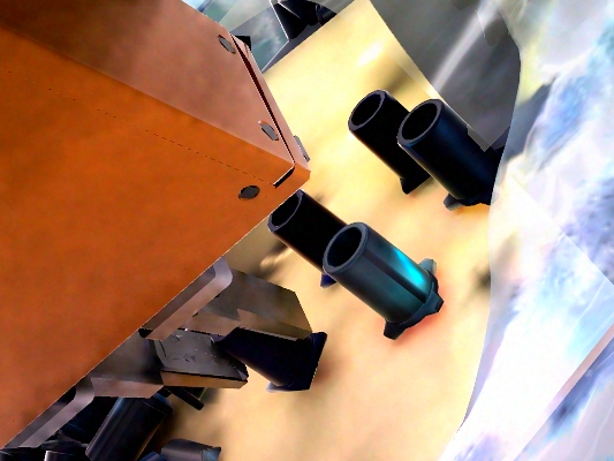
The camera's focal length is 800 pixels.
camera to point column 478, row 339 distance pls
Tell me briefly.
Answer: Close to 22.7 centimetres.
What's the length of the vector from point column 150, row 32 to point column 234, row 155? Tell me briefly.
Answer: About 2.7 centimetres.
When you look at this photo, can you tell me which of the two, point column 313, row 391 or point column 82, row 17, is positioned farther away from the camera that took it? Answer in a sentence.
Answer: My answer is point column 313, row 391.
depth from camera for point column 234, row 155
Tell me briefly.
Answer: Depth: 14.9 centimetres.
